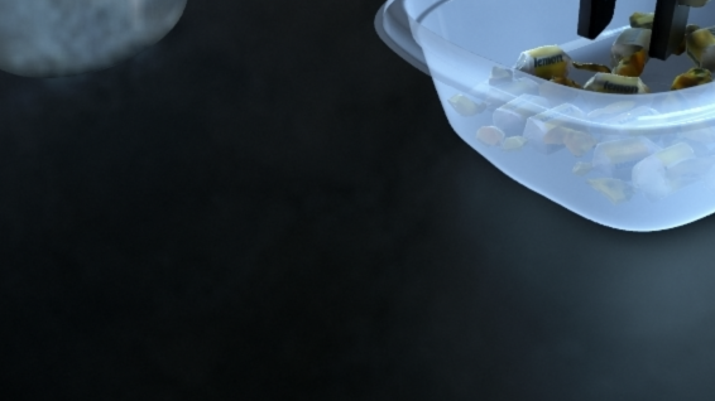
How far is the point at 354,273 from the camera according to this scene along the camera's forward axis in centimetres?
28.7

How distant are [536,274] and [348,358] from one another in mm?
65

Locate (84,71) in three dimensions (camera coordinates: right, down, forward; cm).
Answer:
(-14.7, -7.0, 46.9)

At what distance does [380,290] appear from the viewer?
27.6cm

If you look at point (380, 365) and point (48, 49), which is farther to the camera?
point (48, 49)

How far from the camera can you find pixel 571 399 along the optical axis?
0.224m

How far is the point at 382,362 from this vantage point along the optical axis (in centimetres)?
24.9

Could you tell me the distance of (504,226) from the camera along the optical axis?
29.2 centimetres

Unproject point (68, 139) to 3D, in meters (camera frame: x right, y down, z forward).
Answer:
(-0.139, -0.030, 0.419)

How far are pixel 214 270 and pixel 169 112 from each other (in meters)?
0.142

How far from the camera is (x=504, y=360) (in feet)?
0.788

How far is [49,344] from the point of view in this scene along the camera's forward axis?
28.7 centimetres

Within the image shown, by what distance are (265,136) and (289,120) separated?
0.61 inches

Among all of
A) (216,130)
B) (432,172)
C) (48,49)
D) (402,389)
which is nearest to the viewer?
(402,389)

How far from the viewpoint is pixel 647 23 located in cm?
37.4

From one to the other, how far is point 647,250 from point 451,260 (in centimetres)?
6.2

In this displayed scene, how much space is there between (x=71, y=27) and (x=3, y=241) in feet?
0.448

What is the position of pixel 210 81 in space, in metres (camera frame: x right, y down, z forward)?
(-0.076, -0.061, 0.445)

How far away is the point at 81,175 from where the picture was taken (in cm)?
38.4

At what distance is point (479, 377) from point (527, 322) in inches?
0.99

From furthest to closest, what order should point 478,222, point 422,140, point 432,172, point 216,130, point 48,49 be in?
1. point 48,49
2. point 216,130
3. point 422,140
4. point 432,172
5. point 478,222

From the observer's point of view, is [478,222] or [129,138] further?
[129,138]

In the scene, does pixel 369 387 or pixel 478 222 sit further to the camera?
pixel 478 222
